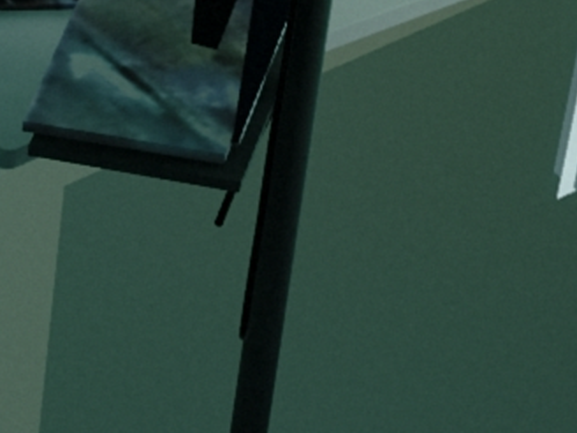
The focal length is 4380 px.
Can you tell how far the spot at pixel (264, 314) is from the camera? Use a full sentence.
The spot at pixel (264, 314) is at a depth of 4.69m.

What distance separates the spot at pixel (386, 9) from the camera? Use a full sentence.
The spot at pixel (386, 9) has a depth from the camera of 4.84m.

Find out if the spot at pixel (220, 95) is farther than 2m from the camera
Yes.

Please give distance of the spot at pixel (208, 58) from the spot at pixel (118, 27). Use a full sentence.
The distance separating the spot at pixel (208, 58) and the spot at pixel (118, 27) is roughly 0.11m.

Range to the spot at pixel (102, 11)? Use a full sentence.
Along the camera's viewing axis, the spot at pixel (102, 11) is 4.58m out.

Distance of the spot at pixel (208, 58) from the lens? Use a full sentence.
From the viewpoint of this photo, the spot at pixel (208, 58) is 4.52m away.

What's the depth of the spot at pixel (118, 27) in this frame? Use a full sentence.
The spot at pixel (118, 27) lies at roughly 4.56m from the camera.

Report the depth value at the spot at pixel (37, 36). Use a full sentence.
The distance from the camera to the spot at pixel (37, 36) is 4.74m.

